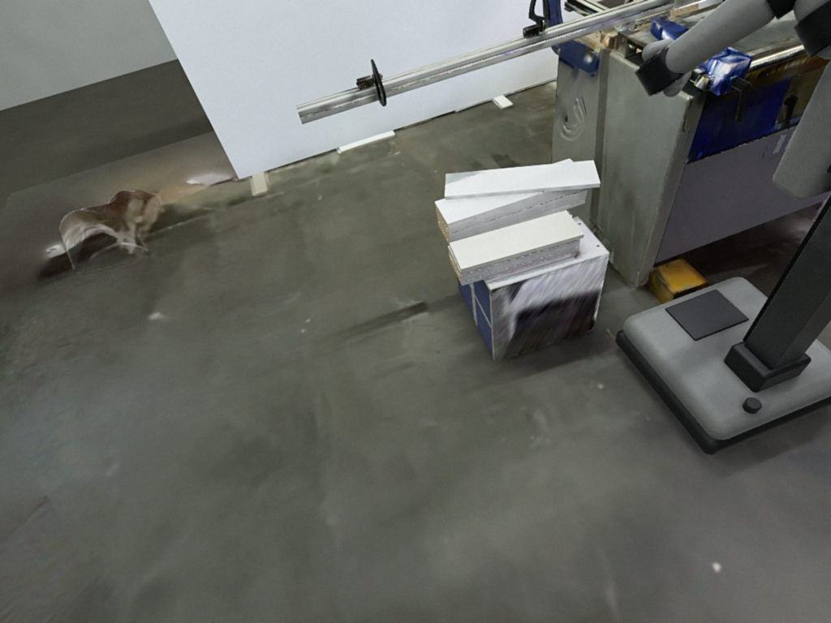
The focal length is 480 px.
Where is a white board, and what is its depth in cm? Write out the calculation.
Position in the image: (519, 238)
Edges: (455, 257), (576, 223)
Size in pixels = √((576 − 455)² + (257 − 223)²) = 126 px
Real size ≈ 40.2 cm
Depth = focal length × real size / size in pixels = 480 × 40.2 / 126 = 153.1 cm
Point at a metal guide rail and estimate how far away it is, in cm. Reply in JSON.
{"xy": [620, 16], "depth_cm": 151.9}
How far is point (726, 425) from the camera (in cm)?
134.8
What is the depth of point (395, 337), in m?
1.96
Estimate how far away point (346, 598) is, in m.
1.38
